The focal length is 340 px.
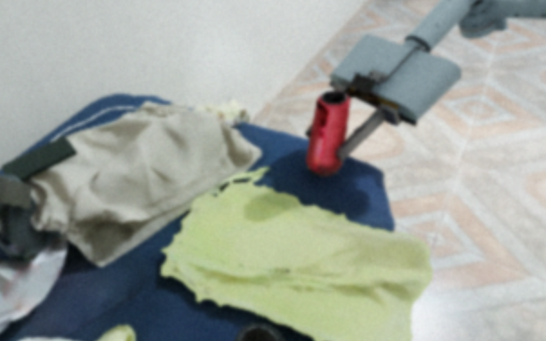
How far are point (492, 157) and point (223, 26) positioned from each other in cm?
133.4

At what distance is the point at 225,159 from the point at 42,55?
0.52 m

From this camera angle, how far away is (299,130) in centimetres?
191.7

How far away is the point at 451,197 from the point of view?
1.62m

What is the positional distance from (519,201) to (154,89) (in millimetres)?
1487

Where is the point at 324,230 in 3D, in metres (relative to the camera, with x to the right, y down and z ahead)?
(0.055, 0.086, 0.520)

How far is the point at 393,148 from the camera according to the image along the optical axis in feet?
6.02

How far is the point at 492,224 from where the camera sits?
1536mm

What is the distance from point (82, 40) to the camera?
76.1 centimetres

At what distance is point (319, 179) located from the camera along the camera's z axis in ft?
2.03

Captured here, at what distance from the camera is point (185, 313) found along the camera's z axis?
429mm

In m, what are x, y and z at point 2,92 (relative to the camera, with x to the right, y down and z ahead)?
(-0.607, -0.174, 0.617)

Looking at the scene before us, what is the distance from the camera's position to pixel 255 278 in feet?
1.50
